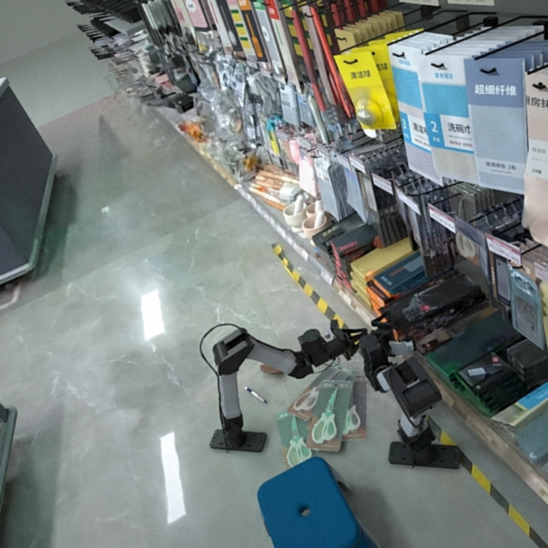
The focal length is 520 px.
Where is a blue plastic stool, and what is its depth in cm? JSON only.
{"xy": [326, 500], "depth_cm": 131.2}
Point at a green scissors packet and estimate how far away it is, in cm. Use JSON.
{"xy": [333, 399], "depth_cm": 175.5}
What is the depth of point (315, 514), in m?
1.29
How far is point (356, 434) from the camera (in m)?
1.67
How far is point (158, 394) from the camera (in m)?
2.10
